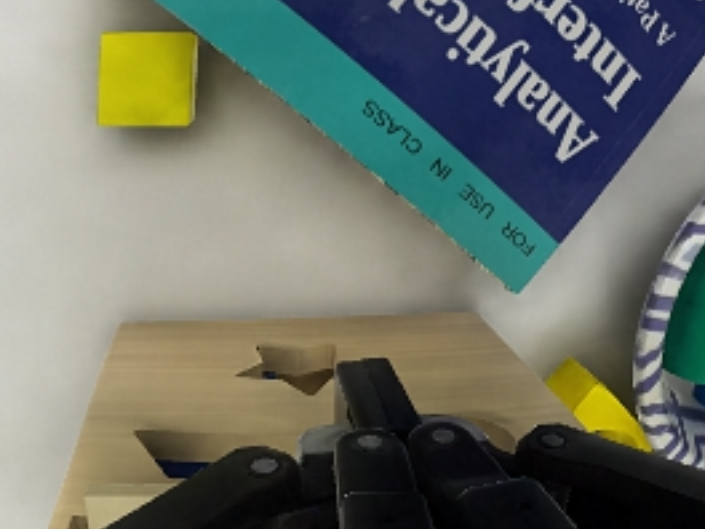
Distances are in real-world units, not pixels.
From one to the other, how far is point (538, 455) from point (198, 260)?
17.3 centimetres

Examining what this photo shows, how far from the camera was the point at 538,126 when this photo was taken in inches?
9.03

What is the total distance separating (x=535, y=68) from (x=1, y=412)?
236mm

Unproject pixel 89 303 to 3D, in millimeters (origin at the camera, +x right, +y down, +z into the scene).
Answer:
(-97, 15, 262)

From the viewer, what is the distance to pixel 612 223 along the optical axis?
291 millimetres

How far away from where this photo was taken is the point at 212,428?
19.1 centimetres

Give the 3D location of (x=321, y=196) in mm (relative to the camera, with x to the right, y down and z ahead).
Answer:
(-11, -25, 266)

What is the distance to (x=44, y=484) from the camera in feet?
0.916

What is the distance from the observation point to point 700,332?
0.903 feet

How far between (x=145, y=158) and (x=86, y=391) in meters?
0.094

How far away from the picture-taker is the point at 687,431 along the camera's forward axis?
0.297 metres

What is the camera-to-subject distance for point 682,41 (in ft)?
0.757

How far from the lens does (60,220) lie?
0.824 feet

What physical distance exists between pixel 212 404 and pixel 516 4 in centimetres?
15.1

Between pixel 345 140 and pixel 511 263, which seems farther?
pixel 511 263
